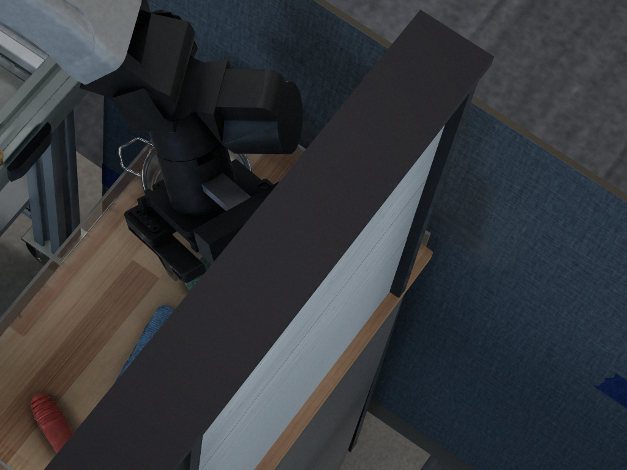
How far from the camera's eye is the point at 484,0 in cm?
232.3

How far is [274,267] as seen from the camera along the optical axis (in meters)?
1.121

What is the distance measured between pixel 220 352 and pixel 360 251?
8.69 inches

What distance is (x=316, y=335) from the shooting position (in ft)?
4.380

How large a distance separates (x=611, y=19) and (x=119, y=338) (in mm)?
1061

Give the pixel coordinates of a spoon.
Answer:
[44, 406]

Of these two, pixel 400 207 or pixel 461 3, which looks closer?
pixel 400 207

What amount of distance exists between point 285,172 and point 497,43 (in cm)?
76.8

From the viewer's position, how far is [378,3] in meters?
2.304

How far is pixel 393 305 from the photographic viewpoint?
1556 millimetres

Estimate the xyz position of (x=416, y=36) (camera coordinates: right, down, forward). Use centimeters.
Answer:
(7.1, -13.8, 120.6)

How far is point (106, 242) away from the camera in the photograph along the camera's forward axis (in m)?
1.555

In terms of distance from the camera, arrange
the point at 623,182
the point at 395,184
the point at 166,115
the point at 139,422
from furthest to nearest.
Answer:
the point at 623,182
the point at 166,115
the point at 395,184
the point at 139,422

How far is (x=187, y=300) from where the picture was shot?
3.626 ft

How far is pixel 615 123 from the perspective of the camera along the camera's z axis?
7.417 ft

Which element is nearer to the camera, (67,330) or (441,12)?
(67,330)

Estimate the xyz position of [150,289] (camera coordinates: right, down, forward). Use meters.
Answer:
(-0.145, 0.049, 1.540)

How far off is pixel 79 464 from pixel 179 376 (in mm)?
83
